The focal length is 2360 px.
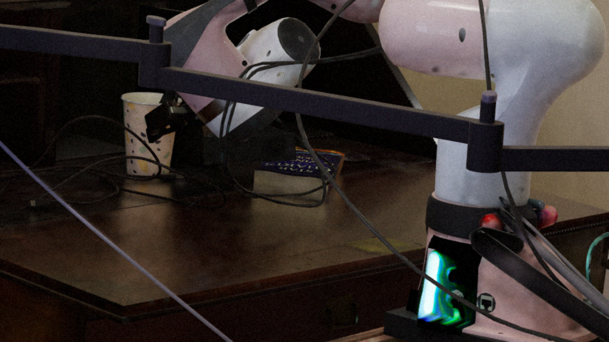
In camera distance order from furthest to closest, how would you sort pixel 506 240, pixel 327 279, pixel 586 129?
pixel 586 129 → pixel 327 279 → pixel 506 240

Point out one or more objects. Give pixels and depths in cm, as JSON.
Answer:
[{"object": "black usb cable", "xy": [78, 167], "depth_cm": 315.6}]

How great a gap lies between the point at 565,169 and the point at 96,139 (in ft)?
4.993

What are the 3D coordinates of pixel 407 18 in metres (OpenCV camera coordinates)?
(0.116, -0.173, 2.661)

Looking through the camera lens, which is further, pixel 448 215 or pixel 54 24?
pixel 54 24

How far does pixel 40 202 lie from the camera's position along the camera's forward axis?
3108 mm

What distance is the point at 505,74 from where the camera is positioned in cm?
264.7

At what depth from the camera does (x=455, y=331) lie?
266.1 cm

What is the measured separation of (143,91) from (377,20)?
546 millimetres

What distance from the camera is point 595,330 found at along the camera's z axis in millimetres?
2577

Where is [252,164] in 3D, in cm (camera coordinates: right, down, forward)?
(-7.7, -0.9, 350.4)

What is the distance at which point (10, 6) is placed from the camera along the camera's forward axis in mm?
3252

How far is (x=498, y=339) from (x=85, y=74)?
1.130m

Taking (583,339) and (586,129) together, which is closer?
(583,339)

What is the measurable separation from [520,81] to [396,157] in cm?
100.7

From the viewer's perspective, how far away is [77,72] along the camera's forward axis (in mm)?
3580

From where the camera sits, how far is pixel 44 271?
2.825 metres

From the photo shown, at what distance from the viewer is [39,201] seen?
122.33 inches
